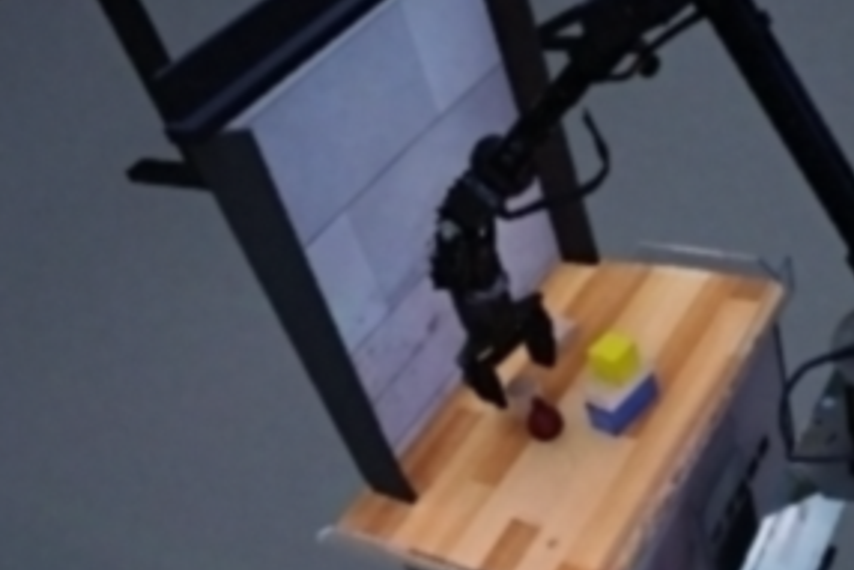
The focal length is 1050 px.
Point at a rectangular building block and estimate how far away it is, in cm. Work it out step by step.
Pixel: (598, 416)
Edges: (591, 425), (656, 395)
Span in pixels = sqrt((656 - 591)^2 + (425 - 395)^2) = 72 px
Actual span: about 6.3 cm
Depth = focal length * actual span / span in pixels = 1050 * 6.3 / 72 = 91.9 cm
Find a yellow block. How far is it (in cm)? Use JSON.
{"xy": [613, 359], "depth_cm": 84.2}
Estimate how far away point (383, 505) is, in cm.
89.6
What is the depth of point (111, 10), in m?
2.46
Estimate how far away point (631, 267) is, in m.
1.06
